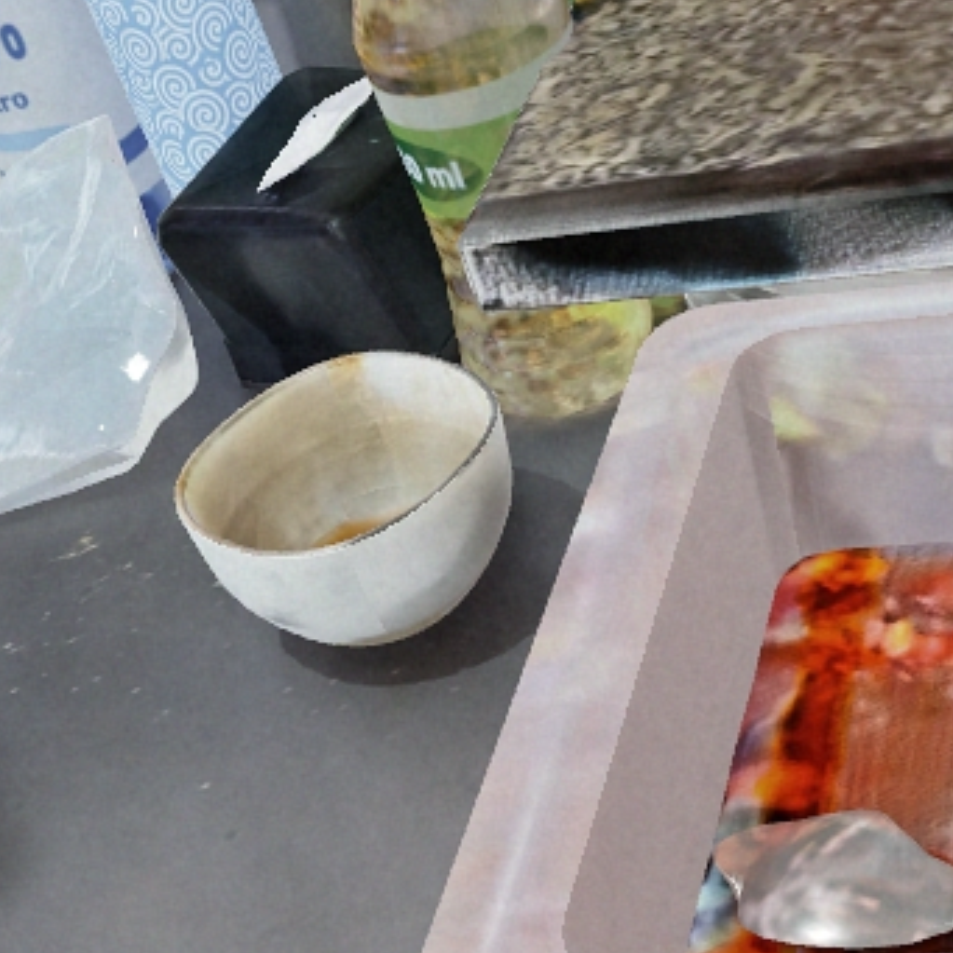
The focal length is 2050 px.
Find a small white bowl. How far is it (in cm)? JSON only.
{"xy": [331, 498], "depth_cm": 78.6}
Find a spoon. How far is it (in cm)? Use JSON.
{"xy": [881, 904], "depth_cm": 52.7}
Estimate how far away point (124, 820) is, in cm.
71.0
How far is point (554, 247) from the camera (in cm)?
63.9
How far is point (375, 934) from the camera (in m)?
0.633
